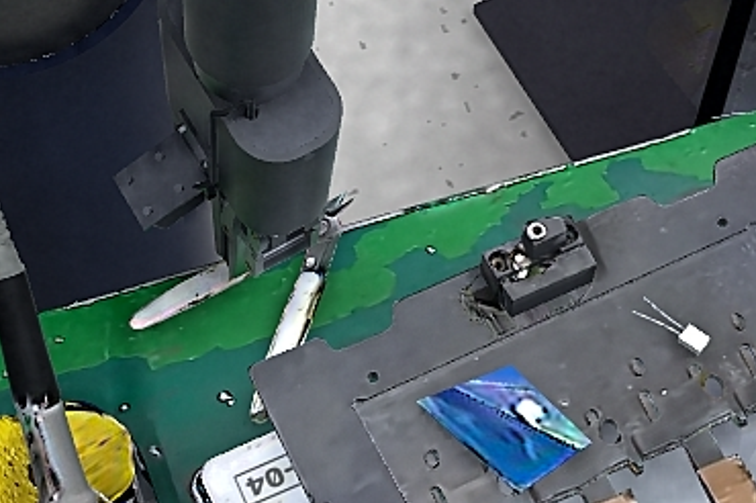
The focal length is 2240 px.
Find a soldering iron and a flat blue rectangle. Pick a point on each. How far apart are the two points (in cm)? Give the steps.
Soldering iron: pixel (45, 409), depth ≈ 89.1 cm
Flat blue rectangle: pixel (530, 422), depth ≈ 88.1 cm
Offset in the image plane ≈ 19.1 cm
Depth offset = 89.1 − 88.1 = 1.0 cm
Straight-line distance = √(offset in the image plane² + depth offset²) = √(19.1² + 1.0²) = 19.1 cm
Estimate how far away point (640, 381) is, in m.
0.890
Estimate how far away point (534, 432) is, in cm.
87.9
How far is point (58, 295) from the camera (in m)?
1.309
